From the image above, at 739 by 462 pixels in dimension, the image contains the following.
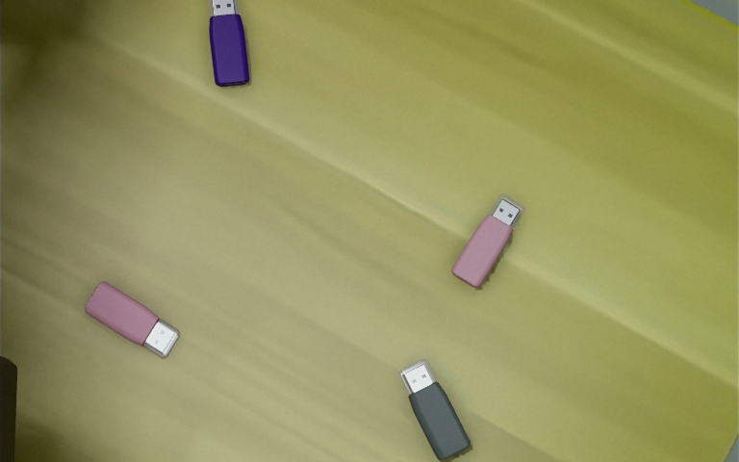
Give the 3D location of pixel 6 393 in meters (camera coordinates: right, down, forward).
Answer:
(-0.169, 0.075, 0.955)

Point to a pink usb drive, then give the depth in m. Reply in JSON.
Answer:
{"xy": [121, 313], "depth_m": 1.135}

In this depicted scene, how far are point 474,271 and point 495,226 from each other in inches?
1.09

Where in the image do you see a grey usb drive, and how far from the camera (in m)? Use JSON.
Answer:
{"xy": [437, 425], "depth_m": 1.119}

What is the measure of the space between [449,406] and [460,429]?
1.4 centimetres

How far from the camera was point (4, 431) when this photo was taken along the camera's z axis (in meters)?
0.952

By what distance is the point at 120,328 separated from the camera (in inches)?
44.63

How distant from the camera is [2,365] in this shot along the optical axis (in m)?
0.952

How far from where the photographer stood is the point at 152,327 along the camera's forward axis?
1133 mm

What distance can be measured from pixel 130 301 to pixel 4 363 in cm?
18.6

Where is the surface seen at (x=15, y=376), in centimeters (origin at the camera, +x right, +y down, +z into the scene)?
(-16.7, 6.9, 96.8)

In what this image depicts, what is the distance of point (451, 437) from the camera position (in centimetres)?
111.8

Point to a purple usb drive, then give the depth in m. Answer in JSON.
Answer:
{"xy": [237, 69], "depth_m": 1.157}

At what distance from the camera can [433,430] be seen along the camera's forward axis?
1.119 metres

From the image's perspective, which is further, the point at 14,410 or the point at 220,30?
the point at 220,30

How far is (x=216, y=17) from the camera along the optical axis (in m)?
1.162

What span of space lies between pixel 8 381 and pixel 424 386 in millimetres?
260

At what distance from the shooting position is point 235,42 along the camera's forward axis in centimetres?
116.0

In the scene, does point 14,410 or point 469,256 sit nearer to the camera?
point 14,410

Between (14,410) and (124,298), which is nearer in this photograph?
(14,410)
